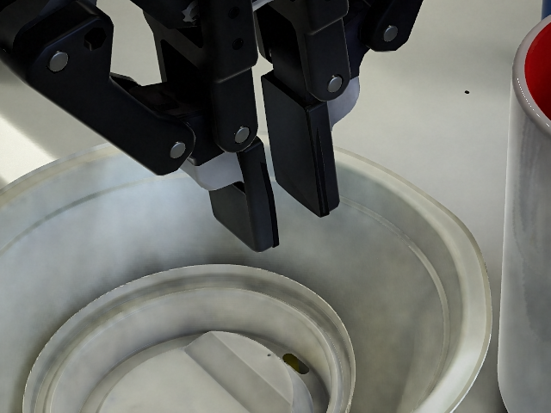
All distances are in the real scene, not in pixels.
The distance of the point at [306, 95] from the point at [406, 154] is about 0.17 m.
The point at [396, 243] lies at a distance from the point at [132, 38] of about 0.20 m.
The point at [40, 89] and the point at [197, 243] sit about 0.16 m from each other.
